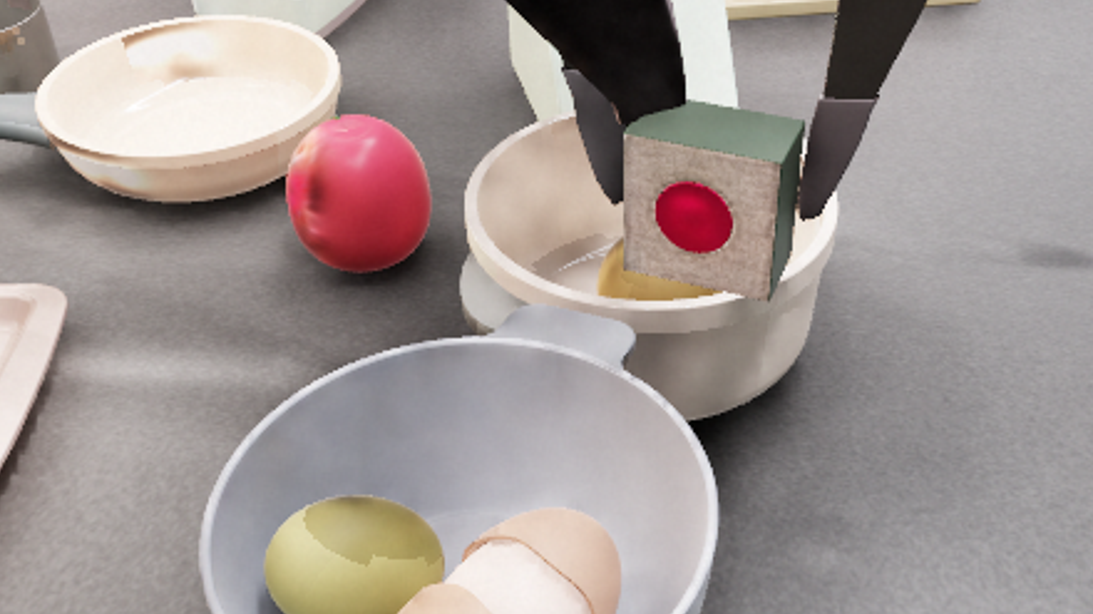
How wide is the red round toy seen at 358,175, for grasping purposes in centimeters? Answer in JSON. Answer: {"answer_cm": 4.9}
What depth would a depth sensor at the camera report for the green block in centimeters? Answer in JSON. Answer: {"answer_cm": 26.6}
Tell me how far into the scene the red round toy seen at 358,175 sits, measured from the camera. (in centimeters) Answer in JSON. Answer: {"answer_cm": 41.7}
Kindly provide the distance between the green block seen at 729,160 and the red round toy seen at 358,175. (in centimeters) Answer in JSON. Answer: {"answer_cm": 19.1}
